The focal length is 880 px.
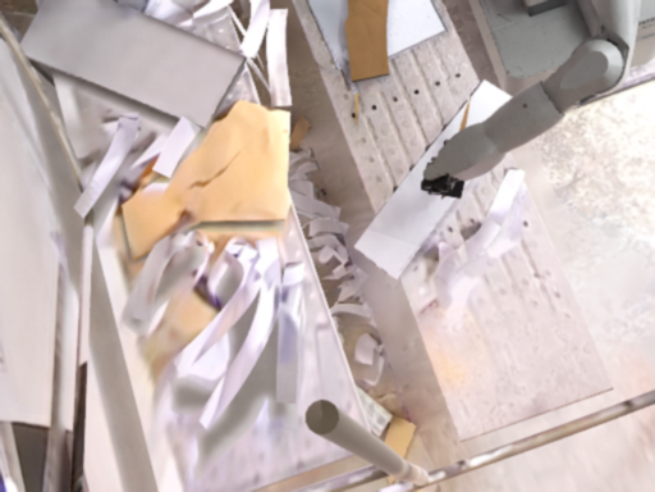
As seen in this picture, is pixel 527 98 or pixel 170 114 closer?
pixel 527 98

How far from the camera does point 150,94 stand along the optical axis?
2.081 metres

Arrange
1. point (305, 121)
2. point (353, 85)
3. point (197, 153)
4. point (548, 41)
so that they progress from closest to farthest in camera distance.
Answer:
point (197, 153), point (353, 85), point (548, 41), point (305, 121)

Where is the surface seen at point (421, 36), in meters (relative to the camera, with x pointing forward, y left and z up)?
(2.443, -0.261, 0.582)

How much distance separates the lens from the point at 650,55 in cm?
273.7

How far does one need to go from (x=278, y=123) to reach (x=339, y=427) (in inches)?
43.12

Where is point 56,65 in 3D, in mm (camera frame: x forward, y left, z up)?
(2148, 661, 439)

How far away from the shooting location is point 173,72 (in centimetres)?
208.5

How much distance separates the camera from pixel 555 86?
1.868m

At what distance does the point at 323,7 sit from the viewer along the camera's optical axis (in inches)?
99.54

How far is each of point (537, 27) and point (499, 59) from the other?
0.148 meters

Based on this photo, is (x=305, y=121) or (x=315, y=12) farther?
(x=305, y=121)

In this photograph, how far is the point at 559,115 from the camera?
6.237ft

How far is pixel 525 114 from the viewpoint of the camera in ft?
6.241

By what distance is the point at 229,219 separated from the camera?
6.452 ft

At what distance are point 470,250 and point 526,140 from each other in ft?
1.355

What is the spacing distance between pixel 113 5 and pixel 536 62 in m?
1.257
